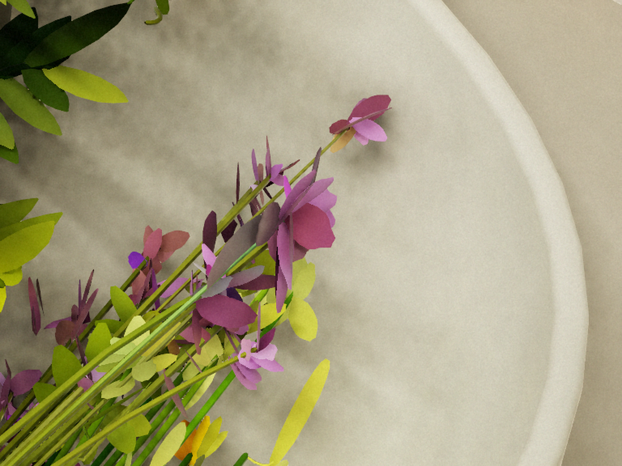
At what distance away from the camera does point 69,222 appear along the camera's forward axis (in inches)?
18.50

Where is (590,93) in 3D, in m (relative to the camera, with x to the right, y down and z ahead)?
(0.066, -0.033, 0.385)

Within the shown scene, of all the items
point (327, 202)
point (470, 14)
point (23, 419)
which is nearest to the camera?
point (23, 419)

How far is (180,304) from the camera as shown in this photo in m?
0.322

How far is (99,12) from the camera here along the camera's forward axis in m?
0.353

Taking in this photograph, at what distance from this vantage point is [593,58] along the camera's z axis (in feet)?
1.246

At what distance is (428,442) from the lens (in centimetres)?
38.9

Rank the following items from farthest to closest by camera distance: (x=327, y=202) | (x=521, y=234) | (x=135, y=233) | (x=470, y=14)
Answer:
(x=135, y=233) > (x=470, y=14) > (x=521, y=234) > (x=327, y=202)

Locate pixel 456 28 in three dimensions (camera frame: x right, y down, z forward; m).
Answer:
(0.035, -0.049, 0.389)

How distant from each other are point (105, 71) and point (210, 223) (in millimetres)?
162

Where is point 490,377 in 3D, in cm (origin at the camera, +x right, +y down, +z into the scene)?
(4.0, 3.2, 36.7)

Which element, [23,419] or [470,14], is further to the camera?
[470,14]

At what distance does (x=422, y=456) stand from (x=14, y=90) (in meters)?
0.130

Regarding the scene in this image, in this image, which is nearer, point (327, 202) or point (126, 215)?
point (327, 202)

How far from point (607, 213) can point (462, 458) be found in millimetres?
74

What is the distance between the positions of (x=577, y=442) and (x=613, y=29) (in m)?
0.129

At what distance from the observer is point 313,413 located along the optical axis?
418 millimetres

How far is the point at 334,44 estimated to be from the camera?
42.9 cm

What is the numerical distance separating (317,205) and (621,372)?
12.7 cm

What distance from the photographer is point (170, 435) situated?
13.19 inches

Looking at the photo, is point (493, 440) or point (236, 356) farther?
point (493, 440)

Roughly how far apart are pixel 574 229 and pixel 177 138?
0.172 m

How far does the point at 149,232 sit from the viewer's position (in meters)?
0.415
